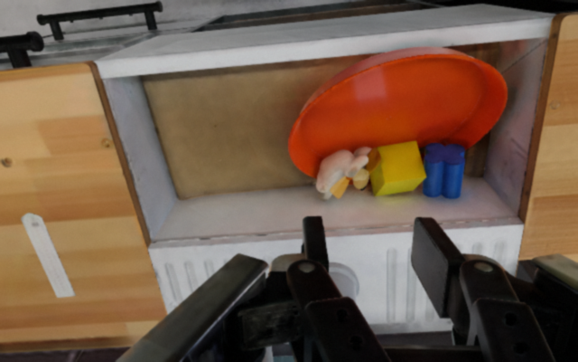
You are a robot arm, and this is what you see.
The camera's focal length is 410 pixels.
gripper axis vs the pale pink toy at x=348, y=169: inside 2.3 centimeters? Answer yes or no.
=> no
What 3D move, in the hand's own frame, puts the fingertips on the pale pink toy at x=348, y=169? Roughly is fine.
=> 2 centimeters right, 3 centimeters down, 21 centimeters forward
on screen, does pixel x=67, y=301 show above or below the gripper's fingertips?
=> below
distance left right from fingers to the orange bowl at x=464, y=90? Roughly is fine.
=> 11 centimeters right
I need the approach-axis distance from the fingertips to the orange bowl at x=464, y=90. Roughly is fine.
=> ~20 centimeters
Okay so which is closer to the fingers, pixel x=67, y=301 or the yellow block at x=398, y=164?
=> the yellow block at x=398, y=164
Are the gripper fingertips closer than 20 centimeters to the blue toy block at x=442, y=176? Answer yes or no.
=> no
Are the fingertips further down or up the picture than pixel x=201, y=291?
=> up
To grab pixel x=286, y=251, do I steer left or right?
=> left
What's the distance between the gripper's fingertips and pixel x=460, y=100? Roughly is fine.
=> ~24 centimeters
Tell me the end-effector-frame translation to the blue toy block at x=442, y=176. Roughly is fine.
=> 11 centimeters right, 4 centimeters down, 22 centimeters forward
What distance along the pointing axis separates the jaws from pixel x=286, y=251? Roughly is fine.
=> ~17 centimeters
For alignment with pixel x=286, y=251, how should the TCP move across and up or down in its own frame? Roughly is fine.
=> 4 centimeters left, 10 centimeters down
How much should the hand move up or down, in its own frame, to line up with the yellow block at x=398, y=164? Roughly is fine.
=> 3 centimeters down
